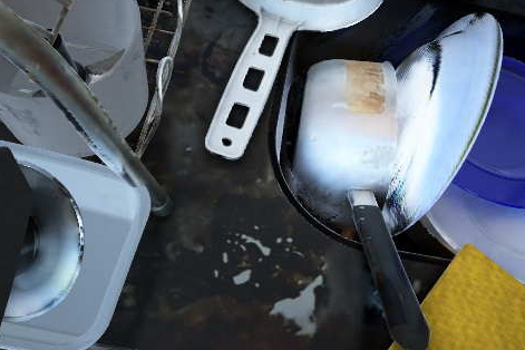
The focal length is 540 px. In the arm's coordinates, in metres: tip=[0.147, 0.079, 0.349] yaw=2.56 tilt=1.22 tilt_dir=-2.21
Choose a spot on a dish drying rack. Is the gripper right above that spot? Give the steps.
Dish drying rack: at (38, 68)
Going straight down, the gripper lands at: (235, 342)
Gap right in the picture ~ -0.099 m
Gap up in the picture ~ 0.094 m
Picture right, in the arm's axes = (cos(yaw), sin(yaw)) = (cos(2.56), sin(2.56)) = (-0.836, 0.549)
Picture up, in the arm's axes = (-sin(yaw), cos(yaw)) = (-0.549, -0.836)
Move = gap right * picture right + gap up * picture up = -0.099 * (-0.836, 0.549) + 0.094 * (-0.549, -0.836) = (0.031, -0.133) m
New position = tip + move = (0.147, 0.079) + (0.031, -0.133) = (0.178, -0.054) m
Distance to move = sqrt(0.031**2 + (-0.133)**2) = 0.137 m
Lined up (within 0.02 m)? 0.137 >= 0.02, so no
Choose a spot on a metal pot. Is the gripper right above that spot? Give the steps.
Metal pot: at (324, 117)
Going straight down, the gripper lands at: (235, 342)
Gap right in the picture ~ 0.065 m
Gap up in the picture ~ 0.184 m
Picture right, in the arm's axes = (cos(yaw), sin(yaw)) = (cos(2.56), sin(2.56)) = (-0.836, 0.549)
Picture up, in the arm's axes = (-sin(yaw), cos(yaw)) = (-0.549, -0.836)
Move = gap right * picture right + gap up * picture up = 0.065 * (-0.836, 0.549) + 0.184 * (-0.549, -0.836) = (-0.155, -0.118) m
New position = tip + move = (0.147, 0.079) + (-0.155, -0.118) = (-0.008, -0.039) m
Distance to move = sqrt((-0.155)**2 + (-0.118)**2) = 0.195 m
Lined up (within 0.02 m)? 0.195 >= 0.02, so no
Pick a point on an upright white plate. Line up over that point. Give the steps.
Upright white plate: at (467, 80)
Going straight down, the gripper lands at: (235, 342)
Gap right in the picture ~ 0.176 m
Gap up in the picture ~ 0.201 m
Picture right, in the arm's axes = (cos(yaw), sin(yaw)) = (cos(2.56), sin(2.56)) = (-0.836, 0.549)
Picture up, in the arm's axes = (-sin(yaw), cos(yaw)) = (-0.549, -0.836)
Move = gap right * picture right + gap up * picture up = 0.176 * (-0.836, 0.549) + 0.201 * (-0.549, -0.836) = (-0.257, -0.071) m
New position = tip + move = (0.147, 0.079) + (-0.257, -0.071) = (-0.110, 0.008) m
Distance to move = sqrt((-0.257)**2 + (-0.071)**2) = 0.267 m
Lined up already (within 0.02 m)? 0.267 >= 0.02, so no
